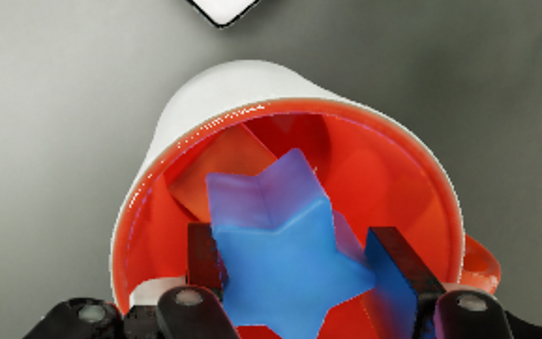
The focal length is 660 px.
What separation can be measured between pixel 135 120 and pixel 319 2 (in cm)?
8.3

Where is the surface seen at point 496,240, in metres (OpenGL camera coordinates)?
(0.096, -0.032, -0.305)

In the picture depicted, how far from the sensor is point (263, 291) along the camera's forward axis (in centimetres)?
16.2

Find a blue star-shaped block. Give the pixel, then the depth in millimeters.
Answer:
(265, 220), 163 millimeters

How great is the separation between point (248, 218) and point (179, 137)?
0.086 ft

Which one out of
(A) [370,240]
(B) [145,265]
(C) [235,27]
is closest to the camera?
(A) [370,240]

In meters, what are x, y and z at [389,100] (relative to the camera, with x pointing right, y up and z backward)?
(0.045, 0.027, -0.278)

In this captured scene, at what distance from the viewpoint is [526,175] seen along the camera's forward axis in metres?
0.297

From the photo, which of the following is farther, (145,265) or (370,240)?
(145,265)

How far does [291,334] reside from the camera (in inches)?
6.59

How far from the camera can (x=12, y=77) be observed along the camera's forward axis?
25.3cm

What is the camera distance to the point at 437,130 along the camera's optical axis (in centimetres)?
28.5

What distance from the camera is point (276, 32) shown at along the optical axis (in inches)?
10.36

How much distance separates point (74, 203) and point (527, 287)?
8.09 inches

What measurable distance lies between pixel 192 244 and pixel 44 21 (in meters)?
0.138

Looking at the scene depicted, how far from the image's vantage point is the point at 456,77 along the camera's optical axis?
0.916 ft

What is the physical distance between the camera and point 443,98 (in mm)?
281
